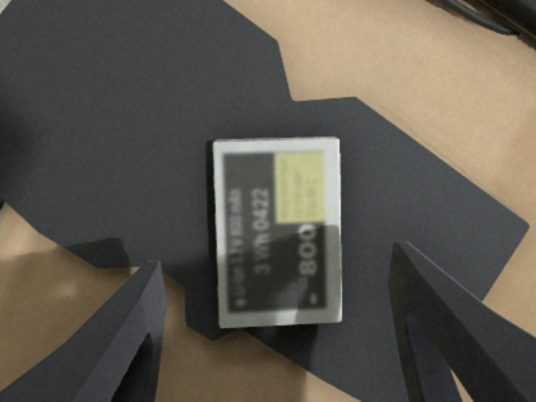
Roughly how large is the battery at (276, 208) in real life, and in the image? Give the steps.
Physical span ≈ 5.1 cm
Opposite edges: (275, 138), (280, 325)
Span in the image = √((280 − 275)² + (325 − 138)²) = 187 px
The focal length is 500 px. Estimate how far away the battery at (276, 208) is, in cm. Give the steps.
Depth = focal length × physical span / span in the image = 500 × 5.1 / 187 = 13.6 cm
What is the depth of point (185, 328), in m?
0.141
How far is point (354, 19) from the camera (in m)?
0.138
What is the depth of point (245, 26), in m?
0.134
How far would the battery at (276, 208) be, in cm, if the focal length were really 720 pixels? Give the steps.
Depth = focal length × physical span / span in the image = 720 × 5.1 / 187 = 19.6 cm
